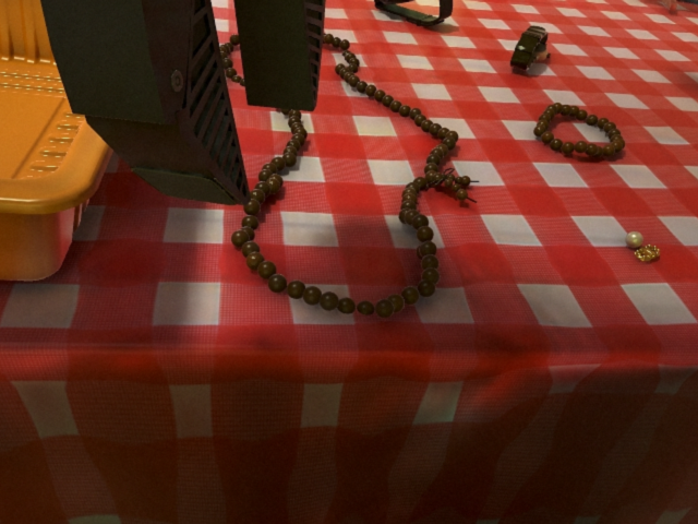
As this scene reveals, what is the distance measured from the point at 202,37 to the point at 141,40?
0.024 meters

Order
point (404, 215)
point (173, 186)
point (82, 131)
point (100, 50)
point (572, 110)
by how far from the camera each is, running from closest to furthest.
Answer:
point (100, 50) < point (173, 186) < point (82, 131) < point (404, 215) < point (572, 110)

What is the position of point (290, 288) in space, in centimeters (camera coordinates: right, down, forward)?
(-2.4, 1.1, 23.1)

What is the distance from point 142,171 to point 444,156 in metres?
0.216

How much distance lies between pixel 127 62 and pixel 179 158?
0.030 meters

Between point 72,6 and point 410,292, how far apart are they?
0.161 meters

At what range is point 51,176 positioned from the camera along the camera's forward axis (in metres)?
0.168

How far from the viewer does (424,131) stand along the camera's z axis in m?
0.360

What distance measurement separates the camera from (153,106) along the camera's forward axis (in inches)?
4.86

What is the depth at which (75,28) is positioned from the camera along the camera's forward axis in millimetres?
118

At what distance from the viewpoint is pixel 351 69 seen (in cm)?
41.6

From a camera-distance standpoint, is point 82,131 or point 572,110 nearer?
point 82,131

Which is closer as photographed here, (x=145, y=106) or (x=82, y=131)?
(x=145, y=106)

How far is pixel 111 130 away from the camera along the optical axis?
137 mm

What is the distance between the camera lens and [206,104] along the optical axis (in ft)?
0.468

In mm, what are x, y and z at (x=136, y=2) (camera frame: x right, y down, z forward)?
(-42, -51, 112)

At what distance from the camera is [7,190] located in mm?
160
